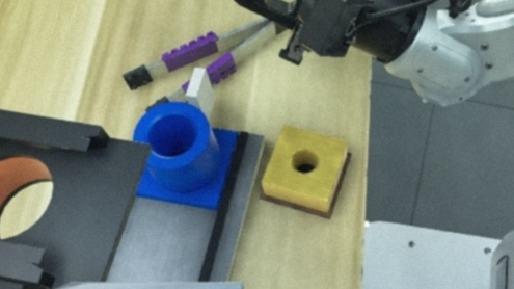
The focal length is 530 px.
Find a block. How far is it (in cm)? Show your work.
Pixel: (291, 166)
Opposite edges: (294, 208), (317, 133)
Size in pixels = sqrt((317 - 294)^2 + (208 - 133)^2) = 78 px
Real size: about 5.6 cm
Depth = focal length * real size / size in pixels = 530 * 5.6 / 78 = 38.1 cm
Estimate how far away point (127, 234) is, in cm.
36.9
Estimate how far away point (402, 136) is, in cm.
124.6
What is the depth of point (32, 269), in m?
0.175
